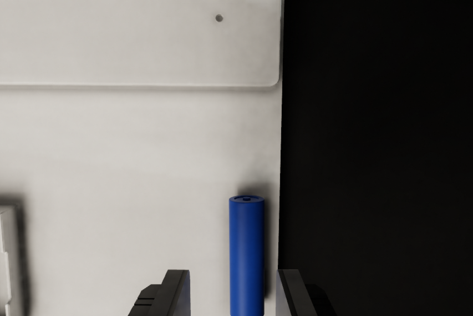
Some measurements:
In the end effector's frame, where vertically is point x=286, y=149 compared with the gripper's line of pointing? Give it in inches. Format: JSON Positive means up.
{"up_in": 1.7}
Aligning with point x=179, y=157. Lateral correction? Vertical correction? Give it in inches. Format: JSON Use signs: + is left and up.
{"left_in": 0.9, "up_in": 1.6}
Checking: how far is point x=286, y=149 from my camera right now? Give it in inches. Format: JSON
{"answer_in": 7.7}
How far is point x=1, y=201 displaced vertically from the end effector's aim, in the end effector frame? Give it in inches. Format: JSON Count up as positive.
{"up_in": 0.9}
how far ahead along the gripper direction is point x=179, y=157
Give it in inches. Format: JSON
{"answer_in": 2.0}
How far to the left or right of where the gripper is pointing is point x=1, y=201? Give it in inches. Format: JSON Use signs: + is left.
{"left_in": 3.8}
